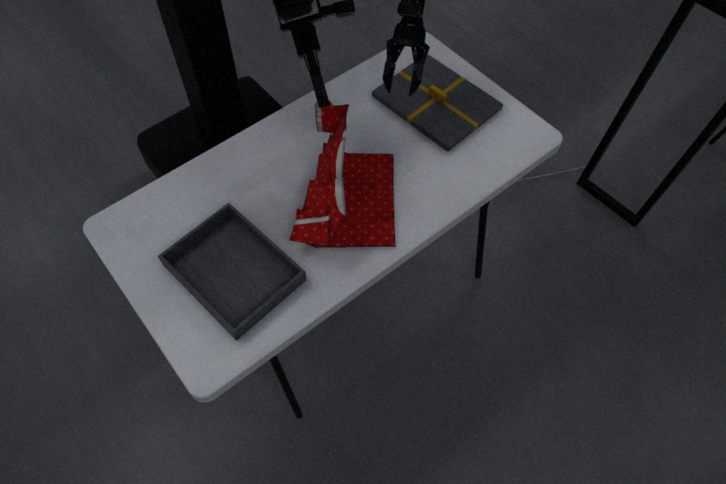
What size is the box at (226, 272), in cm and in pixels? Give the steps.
True size ≈ 22.7 cm
Edges: (197, 301), (265, 235)
Size in the image = sqrt((265 - 197)^2 + (301 - 235)^2) = 95 px
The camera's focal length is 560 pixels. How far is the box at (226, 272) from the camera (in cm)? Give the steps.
Depth = focal length * true size / size in the image = 560 * 22.7 / 95 = 133.8 cm
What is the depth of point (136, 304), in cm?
132.5
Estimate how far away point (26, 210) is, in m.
2.392
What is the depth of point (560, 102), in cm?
263.5
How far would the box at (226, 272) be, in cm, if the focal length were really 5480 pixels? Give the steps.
Depth = focal length * true size / size in the image = 5480 * 22.7 / 95 = 1309.4 cm
